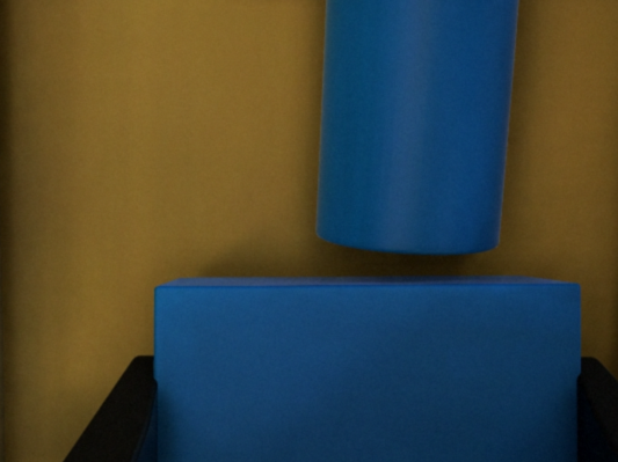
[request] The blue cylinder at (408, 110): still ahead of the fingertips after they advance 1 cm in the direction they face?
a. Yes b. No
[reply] a. Yes
